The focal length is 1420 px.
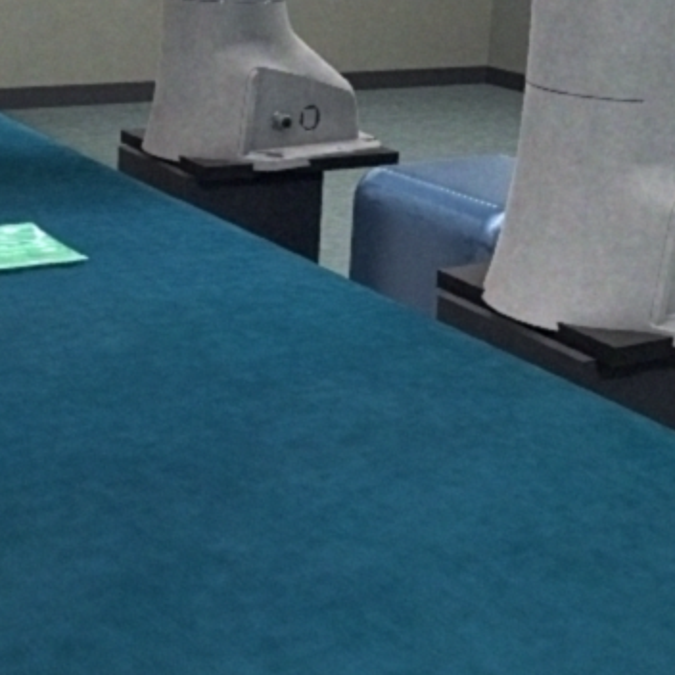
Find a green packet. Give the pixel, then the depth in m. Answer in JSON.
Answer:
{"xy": [29, 242], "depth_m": 0.968}

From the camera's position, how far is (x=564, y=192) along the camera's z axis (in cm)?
84.3

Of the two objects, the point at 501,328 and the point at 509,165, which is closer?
the point at 501,328

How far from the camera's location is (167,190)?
4.099ft

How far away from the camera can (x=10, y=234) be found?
98.1 cm

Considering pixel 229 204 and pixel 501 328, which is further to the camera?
pixel 229 204

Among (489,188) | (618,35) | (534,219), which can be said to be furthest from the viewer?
(489,188)

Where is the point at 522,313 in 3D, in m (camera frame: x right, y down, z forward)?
(0.113, -0.015, 0.866)

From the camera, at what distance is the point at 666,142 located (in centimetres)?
82.9

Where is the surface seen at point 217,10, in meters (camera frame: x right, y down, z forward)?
(-0.103, -0.281, 1.211)

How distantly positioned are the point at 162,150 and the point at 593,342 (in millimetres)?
551

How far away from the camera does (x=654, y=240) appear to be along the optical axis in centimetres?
83.1

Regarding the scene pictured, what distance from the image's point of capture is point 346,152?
1.291 meters

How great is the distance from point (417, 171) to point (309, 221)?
0.486 feet

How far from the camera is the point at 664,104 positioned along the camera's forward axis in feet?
2.691

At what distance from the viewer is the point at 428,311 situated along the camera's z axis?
1.141 meters

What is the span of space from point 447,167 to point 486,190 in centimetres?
8.4

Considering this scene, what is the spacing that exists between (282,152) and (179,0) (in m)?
0.160
